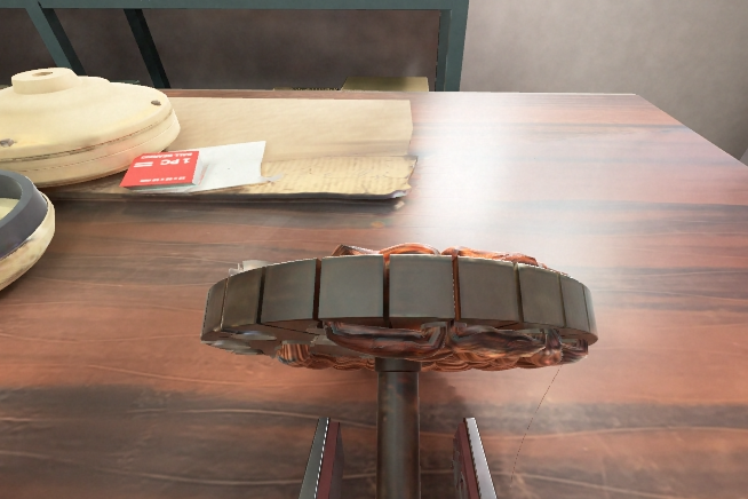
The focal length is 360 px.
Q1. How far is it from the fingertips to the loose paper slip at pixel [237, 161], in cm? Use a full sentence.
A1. Measured from the fingertips, the loose paper slip at pixel [237, 161] is 32 centimetres away.

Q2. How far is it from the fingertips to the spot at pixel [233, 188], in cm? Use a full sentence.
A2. Measured from the fingertips, the spot at pixel [233, 188] is 28 centimetres away.

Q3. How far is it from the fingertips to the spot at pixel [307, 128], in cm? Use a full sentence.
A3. Measured from the fingertips, the spot at pixel [307, 128] is 40 centimetres away.

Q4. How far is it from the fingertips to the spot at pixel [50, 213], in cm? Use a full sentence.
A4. Measured from the fingertips, the spot at pixel [50, 213] is 30 centimetres away.

